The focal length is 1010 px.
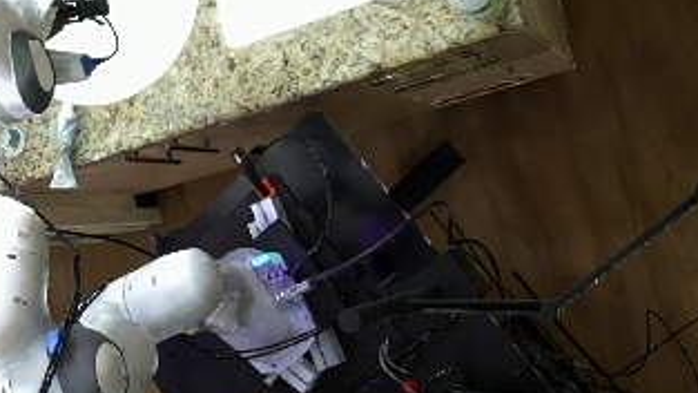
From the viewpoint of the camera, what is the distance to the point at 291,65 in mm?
1707

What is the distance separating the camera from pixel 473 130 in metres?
2.448

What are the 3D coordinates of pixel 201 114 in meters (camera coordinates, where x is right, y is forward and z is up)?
(-0.260, 1.767, 0.144)

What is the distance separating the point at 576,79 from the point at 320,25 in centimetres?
87.9

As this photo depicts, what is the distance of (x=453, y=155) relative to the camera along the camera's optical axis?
7.887ft

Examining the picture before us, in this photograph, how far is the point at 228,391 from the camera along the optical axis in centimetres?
188.0

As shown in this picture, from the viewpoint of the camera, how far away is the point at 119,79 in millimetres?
1957

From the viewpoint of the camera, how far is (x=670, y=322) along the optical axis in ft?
7.561

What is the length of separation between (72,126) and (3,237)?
2.508 feet

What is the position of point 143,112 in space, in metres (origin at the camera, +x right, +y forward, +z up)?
(-0.374, 1.809, 0.152)

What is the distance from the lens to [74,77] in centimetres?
136.1

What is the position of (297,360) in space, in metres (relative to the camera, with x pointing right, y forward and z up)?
(-0.091, 1.782, -0.285)

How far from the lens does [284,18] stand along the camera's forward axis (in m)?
1.711

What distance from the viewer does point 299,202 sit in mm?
1825

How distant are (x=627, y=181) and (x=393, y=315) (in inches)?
40.39

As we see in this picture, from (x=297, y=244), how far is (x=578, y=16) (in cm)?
98.9

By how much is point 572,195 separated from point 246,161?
2.869 feet
